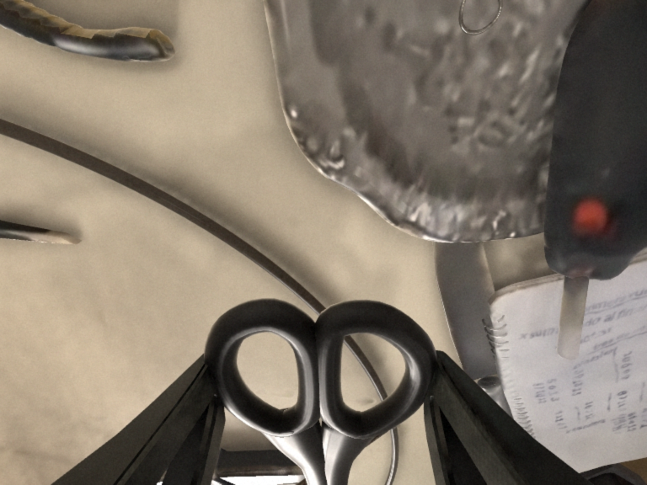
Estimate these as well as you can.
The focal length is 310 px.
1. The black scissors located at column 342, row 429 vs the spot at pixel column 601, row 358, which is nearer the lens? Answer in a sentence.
The black scissors located at column 342, row 429 are nearer the lens.
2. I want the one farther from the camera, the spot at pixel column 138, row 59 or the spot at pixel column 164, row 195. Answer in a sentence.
The spot at pixel column 164, row 195 is more distant.
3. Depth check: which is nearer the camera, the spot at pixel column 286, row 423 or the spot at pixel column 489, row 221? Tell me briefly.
Closer: the spot at pixel column 286, row 423
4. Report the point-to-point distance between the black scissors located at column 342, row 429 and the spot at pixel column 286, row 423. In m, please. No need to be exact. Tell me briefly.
approx 0.02 metres
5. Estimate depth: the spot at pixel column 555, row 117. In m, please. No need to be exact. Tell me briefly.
Close to 0.12 metres.
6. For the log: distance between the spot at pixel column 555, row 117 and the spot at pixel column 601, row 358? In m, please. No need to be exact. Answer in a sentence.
It's about 0.15 metres.
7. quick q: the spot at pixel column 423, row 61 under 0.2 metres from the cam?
Yes.
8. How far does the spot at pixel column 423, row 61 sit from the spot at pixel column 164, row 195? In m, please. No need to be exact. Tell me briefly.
~0.12 metres
